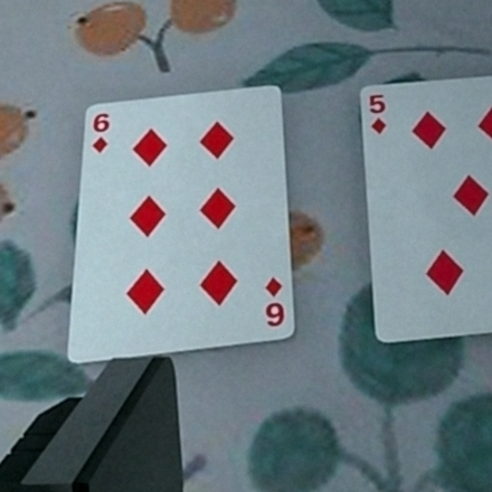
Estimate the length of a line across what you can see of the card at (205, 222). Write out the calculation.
Real size ≈ 5.7 cm
Endpoints: (77, 230), (288, 218)
Apparent size = sqrt((288 - 77)^2 + (230 - 218)^2) = 211 px
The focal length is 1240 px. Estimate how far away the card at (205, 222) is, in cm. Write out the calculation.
Depth = focal length * real size / apparent size = 1240 * 5.7 / 211 = 33.5 cm
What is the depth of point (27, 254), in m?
0.335
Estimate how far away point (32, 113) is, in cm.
36.8
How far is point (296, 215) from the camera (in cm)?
34.1
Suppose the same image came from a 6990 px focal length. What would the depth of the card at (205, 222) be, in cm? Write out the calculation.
Depth = focal length * real size / apparent size = 6990 * 5.7 / 211 = 188.8 cm
